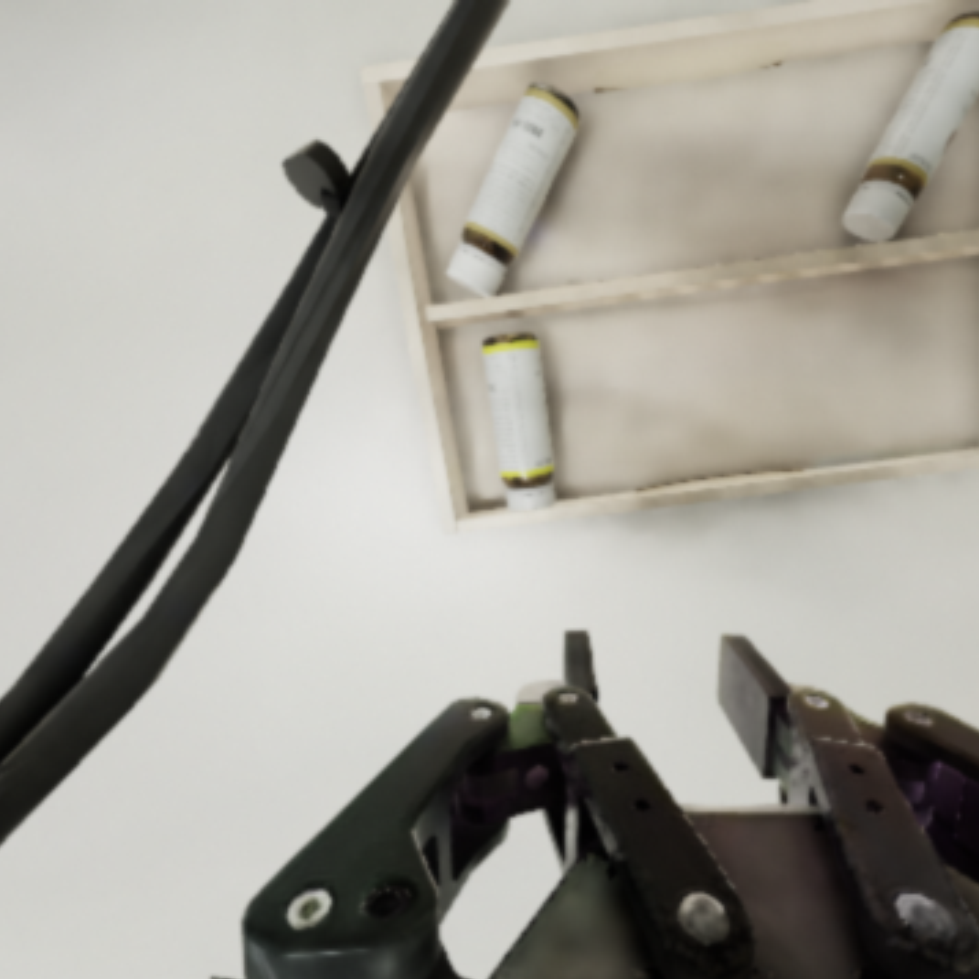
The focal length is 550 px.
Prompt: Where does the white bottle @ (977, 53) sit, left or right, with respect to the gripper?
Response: right

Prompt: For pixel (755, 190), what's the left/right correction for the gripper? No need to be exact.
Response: right: 0.06 m

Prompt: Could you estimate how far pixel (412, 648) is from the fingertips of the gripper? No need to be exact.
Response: approximately 0.15 m

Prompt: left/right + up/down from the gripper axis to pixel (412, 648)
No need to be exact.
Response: left: 0.10 m, then down: 0.04 m

